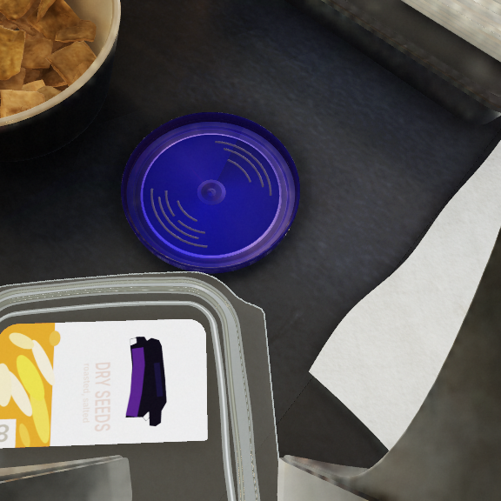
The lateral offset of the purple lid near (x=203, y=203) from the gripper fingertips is 0.4 inches left.
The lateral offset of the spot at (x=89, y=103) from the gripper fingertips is 2.3 inches left.
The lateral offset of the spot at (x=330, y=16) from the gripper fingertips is 2.2 inches right.
